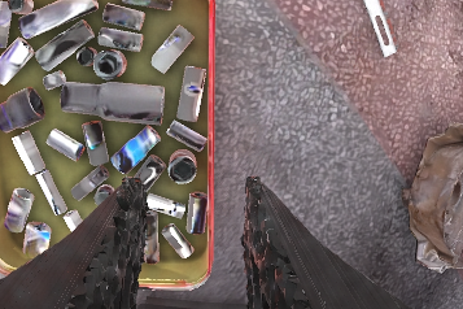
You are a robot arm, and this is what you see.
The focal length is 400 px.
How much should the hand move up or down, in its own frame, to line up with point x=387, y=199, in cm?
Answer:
22 cm down
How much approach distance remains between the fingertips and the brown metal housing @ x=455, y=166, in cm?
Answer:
18 cm
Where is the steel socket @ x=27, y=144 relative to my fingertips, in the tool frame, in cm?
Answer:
16 cm left, then 14 cm down, then 21 cm forward
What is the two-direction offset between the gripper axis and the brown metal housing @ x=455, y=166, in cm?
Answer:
25 cm right, then 15 cm down
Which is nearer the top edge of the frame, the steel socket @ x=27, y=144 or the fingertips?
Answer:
the steel socket @ x=27, y=144
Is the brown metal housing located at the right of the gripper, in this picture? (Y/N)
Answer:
Y
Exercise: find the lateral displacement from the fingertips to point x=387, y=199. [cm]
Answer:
21 cm right
